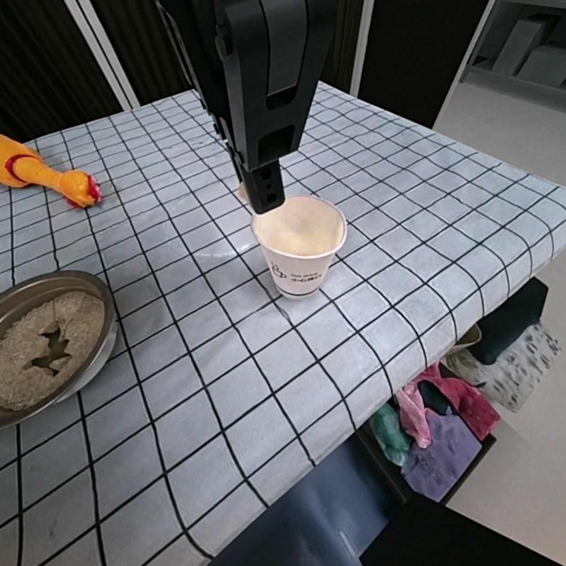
The depth of the point at x=57, y=356 is 225 millimeters.
The depth of the white cup at x=285, y=245 is 250 millimeters.
The depth of the rubber chicken at x=10, y=154 is 346 millimeters.
